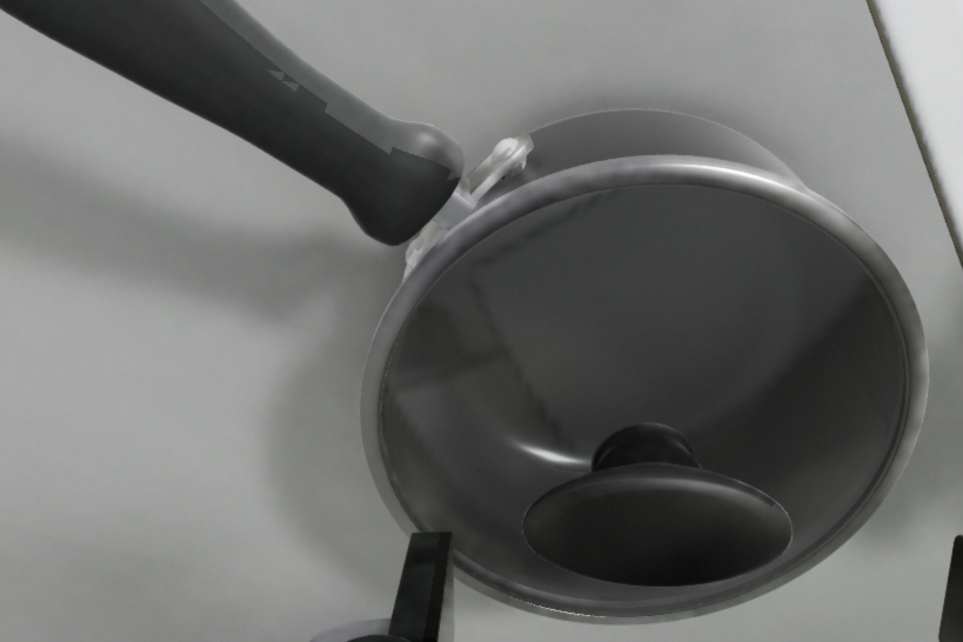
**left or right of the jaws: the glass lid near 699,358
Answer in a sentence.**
Aligning the TCP with the glass lid near 699,358 requires a shift to the right.

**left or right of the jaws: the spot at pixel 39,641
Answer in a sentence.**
Aligning the TCP with the spot at pixel 39,641 requires a shift to the left.

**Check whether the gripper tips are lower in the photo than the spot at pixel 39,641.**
No.

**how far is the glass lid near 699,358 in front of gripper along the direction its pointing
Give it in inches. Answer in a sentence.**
Measured along the approach axis, the fingertips are short of the glass lid near 699,358 by 2.4 inches.

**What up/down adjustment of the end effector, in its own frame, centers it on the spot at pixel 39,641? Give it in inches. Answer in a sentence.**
For the arm to point straight at the spot at pixel 39,641, its up/down shift in the tool frame is 6.0 inches down.

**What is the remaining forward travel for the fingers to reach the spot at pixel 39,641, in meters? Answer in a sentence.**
The forward offset of the spot at pixel 39,641 from the gripper's fingertips along the gripper's axis is 0.212 meters.

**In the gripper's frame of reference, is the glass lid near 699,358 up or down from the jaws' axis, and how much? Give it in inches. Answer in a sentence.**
The up/down offset of the glass lid near 699,358 from the tool axis, in the gripper's own frame, is 0.9 inches up.

